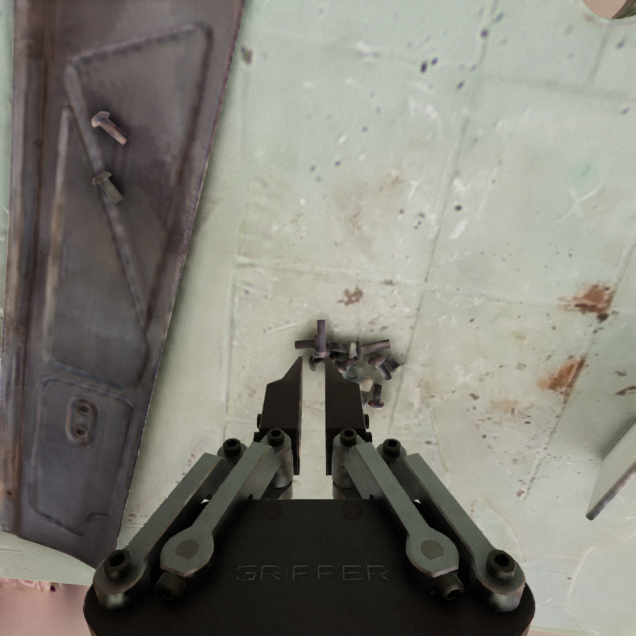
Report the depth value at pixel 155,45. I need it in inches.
About 7in
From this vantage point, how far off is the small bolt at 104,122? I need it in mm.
About 185mm
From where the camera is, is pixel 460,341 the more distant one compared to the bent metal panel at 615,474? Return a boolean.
True
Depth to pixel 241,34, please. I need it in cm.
About 18cm
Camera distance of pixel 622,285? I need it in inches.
About 9in
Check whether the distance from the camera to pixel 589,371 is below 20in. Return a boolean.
True
